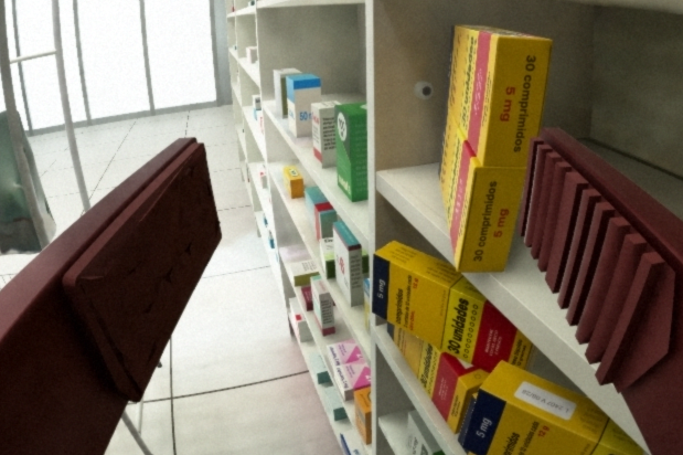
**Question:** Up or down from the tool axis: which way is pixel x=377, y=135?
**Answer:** Down

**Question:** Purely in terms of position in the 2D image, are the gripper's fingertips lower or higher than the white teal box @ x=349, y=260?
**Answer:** Higher

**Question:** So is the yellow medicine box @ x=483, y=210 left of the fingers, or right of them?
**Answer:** Right

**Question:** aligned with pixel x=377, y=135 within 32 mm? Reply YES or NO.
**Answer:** NO

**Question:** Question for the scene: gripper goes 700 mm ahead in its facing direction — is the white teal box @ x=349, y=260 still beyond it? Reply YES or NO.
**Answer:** NO

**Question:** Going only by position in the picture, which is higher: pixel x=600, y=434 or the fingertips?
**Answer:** The fingertips

